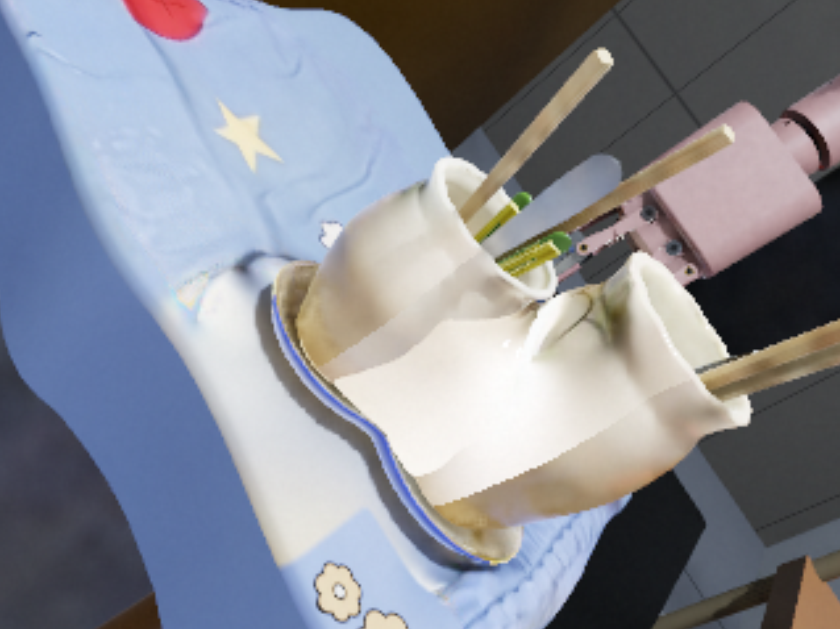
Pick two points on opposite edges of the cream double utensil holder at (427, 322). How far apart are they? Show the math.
Physical size: about 17.3 cm
Edge pixels: (386, 194), (637, 490)
Size in the image = sqrt((637 - 386)^2 + (490 - 194)^2) = 388 px
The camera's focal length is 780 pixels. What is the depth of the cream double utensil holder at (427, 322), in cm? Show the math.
Distance = focal length * physical size / size in the image = 780 * 17.3 / 388 = 34.8 cm
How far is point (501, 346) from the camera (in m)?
0.349
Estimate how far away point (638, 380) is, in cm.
32.1
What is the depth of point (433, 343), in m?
0.346
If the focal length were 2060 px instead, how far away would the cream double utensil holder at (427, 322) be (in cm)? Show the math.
Distance = focal length * physical size / size in the image = 2060 * 17.3 / 388 = 91.9 cm
